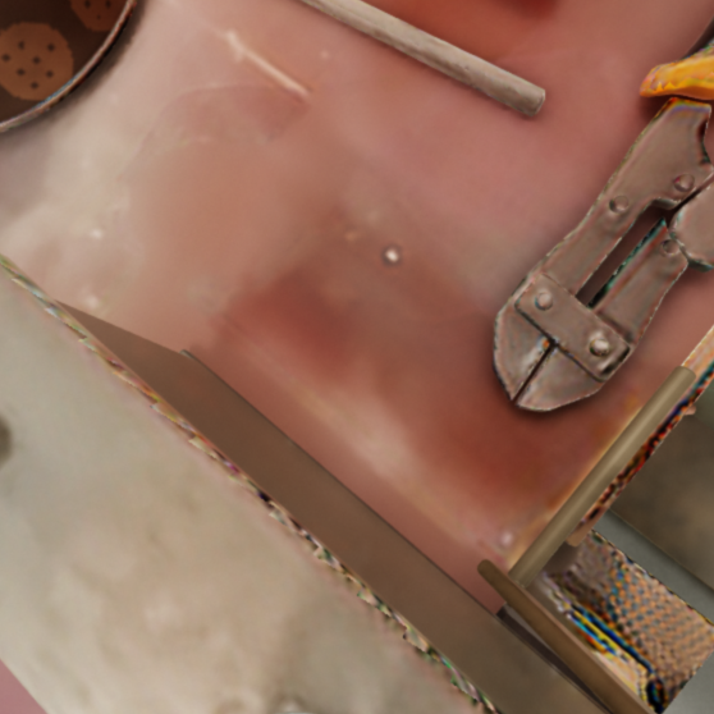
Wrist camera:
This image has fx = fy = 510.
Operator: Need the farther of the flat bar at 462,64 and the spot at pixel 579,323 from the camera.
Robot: the flat bar at 462,64
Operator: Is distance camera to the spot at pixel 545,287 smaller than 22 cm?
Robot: yep
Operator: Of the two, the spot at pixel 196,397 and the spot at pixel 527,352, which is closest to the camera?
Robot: the spot at pixel 196,397
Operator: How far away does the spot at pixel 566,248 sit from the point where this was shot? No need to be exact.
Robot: around 17 cm
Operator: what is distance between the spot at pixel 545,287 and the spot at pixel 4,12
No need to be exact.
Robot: around 19 cm
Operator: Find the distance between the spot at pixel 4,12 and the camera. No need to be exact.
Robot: around 17 cm
